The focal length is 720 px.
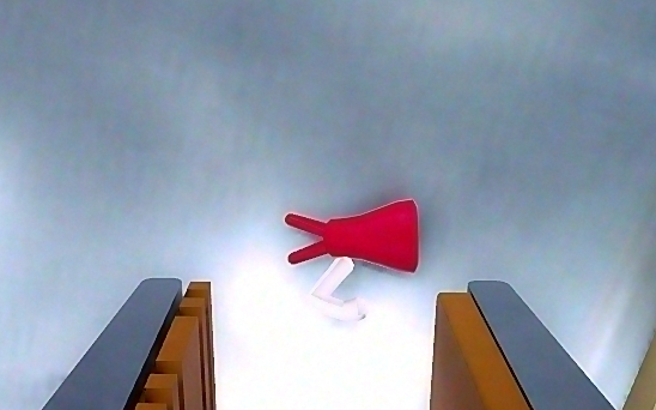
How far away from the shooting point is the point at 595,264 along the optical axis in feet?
0.282

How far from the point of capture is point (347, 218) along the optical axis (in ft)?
0.268

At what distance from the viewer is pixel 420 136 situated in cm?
8.2

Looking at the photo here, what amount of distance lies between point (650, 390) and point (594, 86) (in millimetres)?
36

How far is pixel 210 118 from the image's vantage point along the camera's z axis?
0.081 m

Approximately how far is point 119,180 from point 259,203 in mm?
17

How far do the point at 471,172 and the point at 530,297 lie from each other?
1.7cm

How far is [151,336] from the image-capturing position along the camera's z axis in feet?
0.191

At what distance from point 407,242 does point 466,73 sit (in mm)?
19

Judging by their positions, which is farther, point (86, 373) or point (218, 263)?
point (218, 263)

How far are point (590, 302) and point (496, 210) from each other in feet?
0.055

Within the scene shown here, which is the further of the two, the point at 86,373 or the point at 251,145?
the point at 251,145

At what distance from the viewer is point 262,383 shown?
0.296ft

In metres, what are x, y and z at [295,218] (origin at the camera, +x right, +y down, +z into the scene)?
(-0.004, 0.002, 0.082)

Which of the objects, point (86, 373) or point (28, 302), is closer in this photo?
point (86, 373)

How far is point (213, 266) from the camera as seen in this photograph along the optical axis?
0.086 m

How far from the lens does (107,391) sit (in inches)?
1.96

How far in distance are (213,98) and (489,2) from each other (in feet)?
0.103

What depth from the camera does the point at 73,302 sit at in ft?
0.285

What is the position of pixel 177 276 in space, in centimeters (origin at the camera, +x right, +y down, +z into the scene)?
(-1.8, 0.9, 8.6)

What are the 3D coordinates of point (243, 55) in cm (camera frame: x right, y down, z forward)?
(-0.9, -1.6, 7.9)
